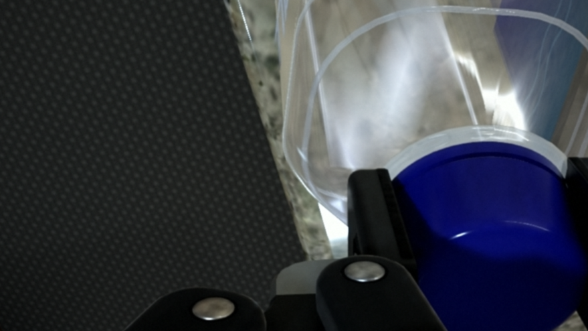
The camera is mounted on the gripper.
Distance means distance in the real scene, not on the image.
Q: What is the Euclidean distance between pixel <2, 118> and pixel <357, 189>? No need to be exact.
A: Estimated: 146 centimetres.
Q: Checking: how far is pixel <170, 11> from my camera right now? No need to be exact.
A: It's 142 centimetres away.
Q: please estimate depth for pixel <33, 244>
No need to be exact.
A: 172 centimetres.
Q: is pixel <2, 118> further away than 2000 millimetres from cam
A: No
